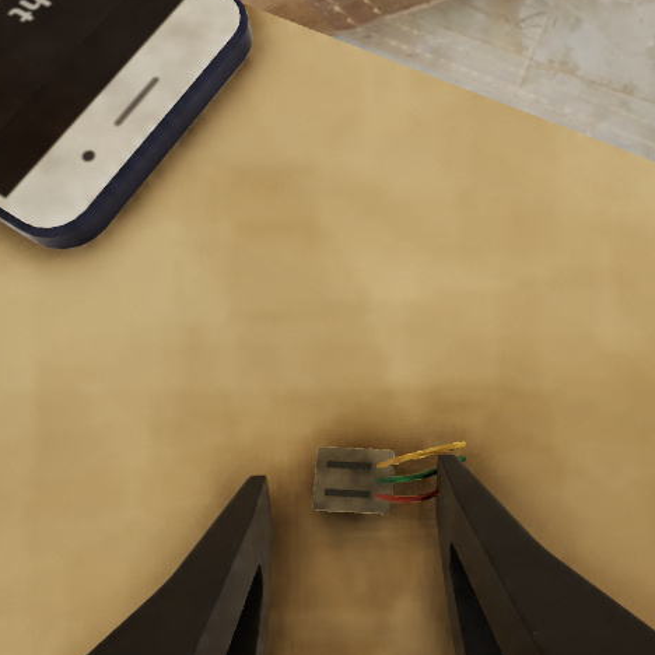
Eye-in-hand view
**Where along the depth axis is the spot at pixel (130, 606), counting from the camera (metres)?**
0.117 metres

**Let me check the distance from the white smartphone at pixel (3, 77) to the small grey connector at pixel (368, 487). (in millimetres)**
120 millimetres

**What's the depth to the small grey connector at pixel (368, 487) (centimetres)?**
11.0 centimetres

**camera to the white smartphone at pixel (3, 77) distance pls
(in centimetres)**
14.2 centimetres

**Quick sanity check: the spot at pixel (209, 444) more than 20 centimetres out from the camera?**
nope

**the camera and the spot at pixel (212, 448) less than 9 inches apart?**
yep

